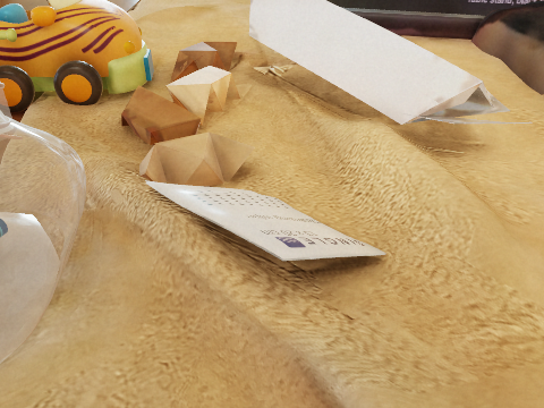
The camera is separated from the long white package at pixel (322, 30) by 13 inches.
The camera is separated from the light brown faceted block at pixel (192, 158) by 10 inches.
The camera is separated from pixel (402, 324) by 7 inches.
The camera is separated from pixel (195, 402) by 6 inches.
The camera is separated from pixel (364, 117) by 14 inches.
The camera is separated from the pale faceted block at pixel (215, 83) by 14 inches.
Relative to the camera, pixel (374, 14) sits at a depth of 22 inches.
